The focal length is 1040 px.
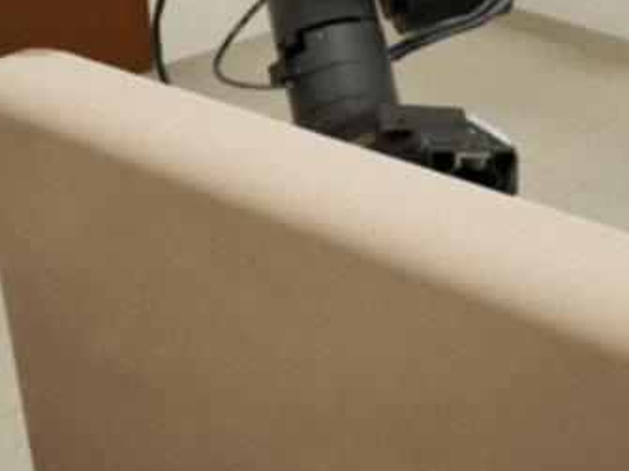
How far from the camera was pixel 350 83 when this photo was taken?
51.0 cm

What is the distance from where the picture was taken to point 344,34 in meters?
0.51

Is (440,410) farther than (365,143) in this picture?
No

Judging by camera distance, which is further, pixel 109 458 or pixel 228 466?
pixel 109 458

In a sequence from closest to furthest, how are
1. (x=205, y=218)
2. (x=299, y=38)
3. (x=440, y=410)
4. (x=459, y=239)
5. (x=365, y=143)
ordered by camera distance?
(x=459, y=239) → (x=440, y=410) → (x=205, y=218) → (x=365, y=143) → (x=299, y=38)

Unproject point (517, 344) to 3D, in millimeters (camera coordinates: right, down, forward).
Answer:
(68, 36, 351)

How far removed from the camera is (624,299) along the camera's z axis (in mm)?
330

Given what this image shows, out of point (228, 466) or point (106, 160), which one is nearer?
point (106, 160)

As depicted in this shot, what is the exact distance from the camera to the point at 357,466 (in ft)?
1.41

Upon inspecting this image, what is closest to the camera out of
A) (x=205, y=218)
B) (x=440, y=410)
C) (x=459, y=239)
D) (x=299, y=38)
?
(x=459, y=239)

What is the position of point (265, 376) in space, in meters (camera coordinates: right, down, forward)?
(-0.021, 0.060, 0.444)

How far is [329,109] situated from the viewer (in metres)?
0.51

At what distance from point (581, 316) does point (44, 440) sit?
0.37m

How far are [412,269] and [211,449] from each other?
176 millimetres

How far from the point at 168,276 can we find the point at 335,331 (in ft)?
0.30

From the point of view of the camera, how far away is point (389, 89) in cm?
52.0

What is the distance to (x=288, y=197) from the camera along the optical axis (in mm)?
397

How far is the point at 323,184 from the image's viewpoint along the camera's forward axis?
0.40 m

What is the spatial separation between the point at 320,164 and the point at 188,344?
11.5 centimetres

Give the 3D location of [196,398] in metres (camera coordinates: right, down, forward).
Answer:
(-0.055, 0.075, 0.484)

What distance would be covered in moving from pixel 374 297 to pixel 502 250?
0.177ft

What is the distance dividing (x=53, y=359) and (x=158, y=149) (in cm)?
17.3

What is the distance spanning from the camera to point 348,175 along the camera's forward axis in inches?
15.74
